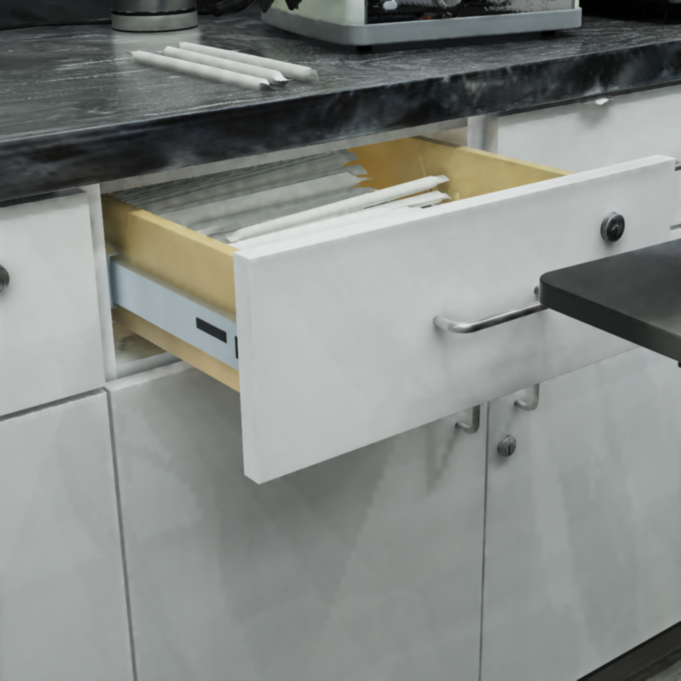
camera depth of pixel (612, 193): 0.94 metres
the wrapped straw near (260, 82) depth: 1.00 metres
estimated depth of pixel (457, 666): 1.33 metres
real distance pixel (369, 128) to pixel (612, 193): 0.22 metres
